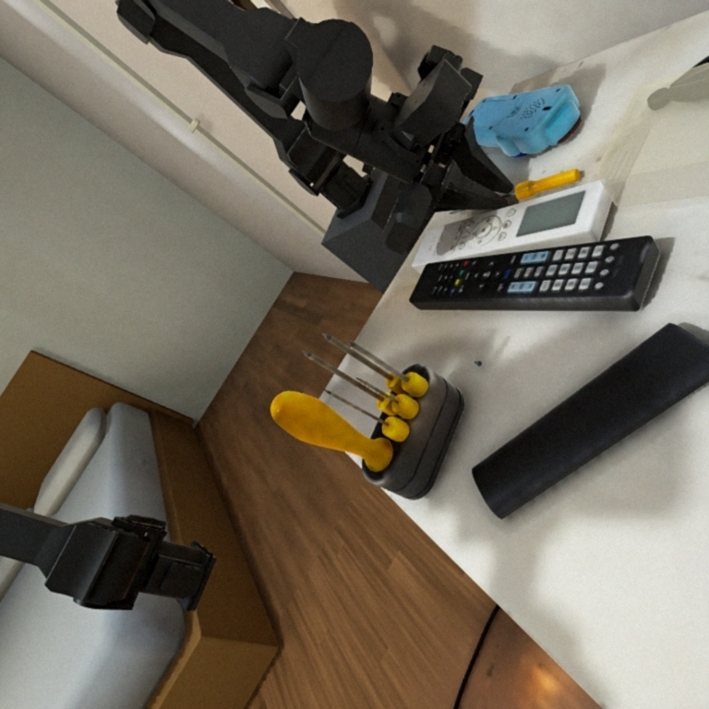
**Question:** What is the Euclidean distance between the black elongated bar near (555,437) and the blue toy phone near (553,114)? (Unit: centimetres) Just the number.
**Answer:** 32

**Question:** Could you figure out which of the black elongated bar near (555,437) and the blue toy phone near (553,114) is farther away?
**Answer:** blue toy phone

**Question:** Looking at this photo, what's the depth of the large yellow screwdriver near (341,433)? (Unit: centimetres) Just the number.
**Answer:** 28

